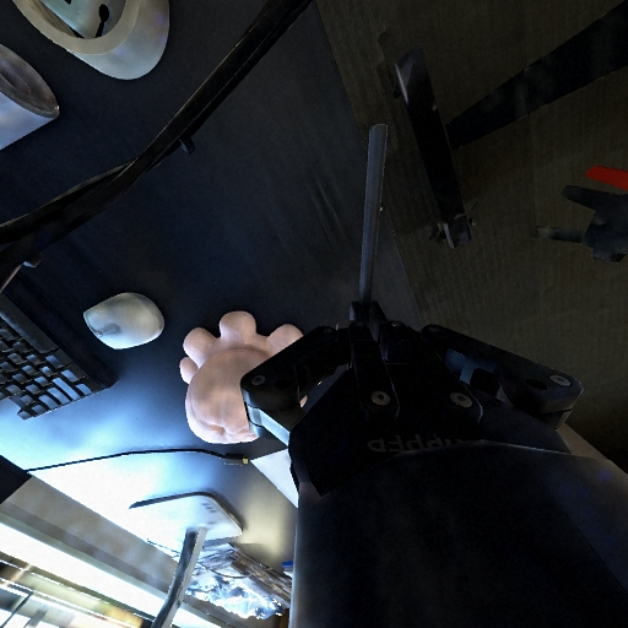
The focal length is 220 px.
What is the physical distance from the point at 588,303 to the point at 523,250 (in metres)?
0.451

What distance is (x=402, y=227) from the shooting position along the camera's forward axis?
888 mm

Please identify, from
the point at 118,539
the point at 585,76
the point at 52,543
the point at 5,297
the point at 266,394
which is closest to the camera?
the point at 266,394

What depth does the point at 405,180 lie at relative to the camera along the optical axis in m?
0.819

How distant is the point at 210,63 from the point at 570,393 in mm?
302

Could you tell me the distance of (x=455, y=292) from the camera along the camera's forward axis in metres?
0.997

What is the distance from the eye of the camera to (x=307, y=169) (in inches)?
7.94

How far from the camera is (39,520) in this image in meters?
0.498

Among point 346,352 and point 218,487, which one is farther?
point 218,487

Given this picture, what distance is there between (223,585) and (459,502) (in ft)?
2.790

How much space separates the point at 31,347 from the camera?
0.262 m

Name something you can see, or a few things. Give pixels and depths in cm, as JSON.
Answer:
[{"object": "white computer mouse", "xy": [144, 321], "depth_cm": 24.9}]

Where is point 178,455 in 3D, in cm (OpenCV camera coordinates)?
(-24.5, 25.6, 39.2)

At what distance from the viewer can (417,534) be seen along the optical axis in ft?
0.096

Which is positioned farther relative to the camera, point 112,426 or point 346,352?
point 112,426

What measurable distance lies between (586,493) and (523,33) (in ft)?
4.001

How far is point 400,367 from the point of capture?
93mm

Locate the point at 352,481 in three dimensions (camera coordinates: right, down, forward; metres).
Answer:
(0.007, 0.031, 0.040)
